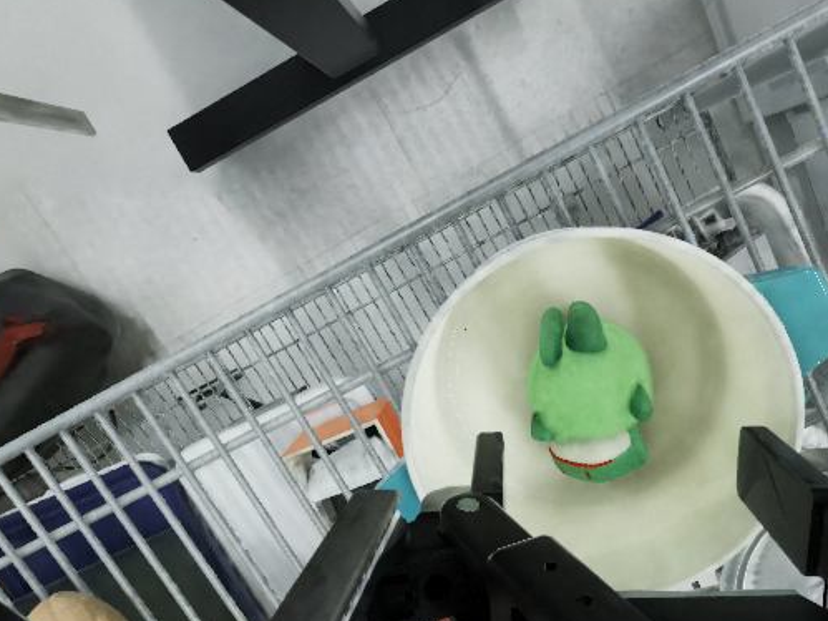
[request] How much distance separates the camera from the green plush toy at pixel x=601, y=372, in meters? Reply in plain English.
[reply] The camera sees the green plush toy at pixel x=601, y=372 at a depth of 0.191 m.
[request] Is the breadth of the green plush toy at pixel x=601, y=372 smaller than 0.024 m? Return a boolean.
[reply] False
